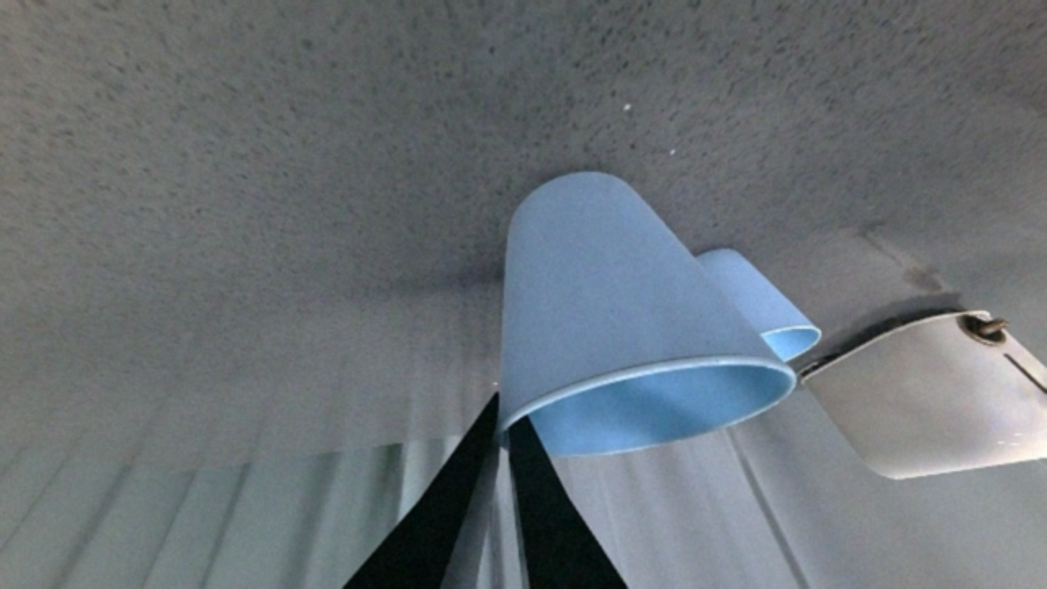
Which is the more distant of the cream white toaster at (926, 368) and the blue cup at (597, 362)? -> The cream white toaster, by depth.
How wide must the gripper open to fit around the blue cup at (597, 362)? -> Something like 6.2 centimetres.
